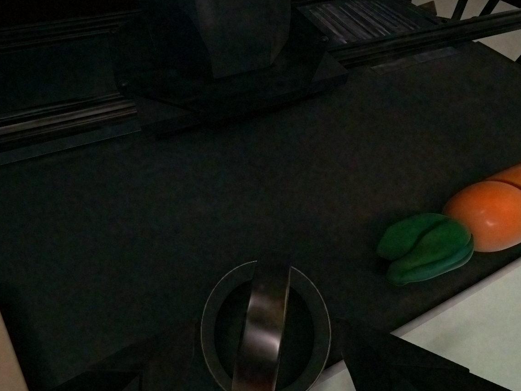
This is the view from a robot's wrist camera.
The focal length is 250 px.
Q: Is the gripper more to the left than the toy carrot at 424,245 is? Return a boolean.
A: True
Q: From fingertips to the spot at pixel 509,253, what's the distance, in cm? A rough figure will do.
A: 18 cm away.
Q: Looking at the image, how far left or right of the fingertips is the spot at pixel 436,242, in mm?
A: I'd say 92 mm right.
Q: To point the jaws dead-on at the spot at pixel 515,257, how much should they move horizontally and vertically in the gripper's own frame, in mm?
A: Move 161 mm right and 15 mm down.
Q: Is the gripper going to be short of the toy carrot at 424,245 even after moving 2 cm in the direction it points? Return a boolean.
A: True
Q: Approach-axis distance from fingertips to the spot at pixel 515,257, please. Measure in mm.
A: About 79 mm along the axis.
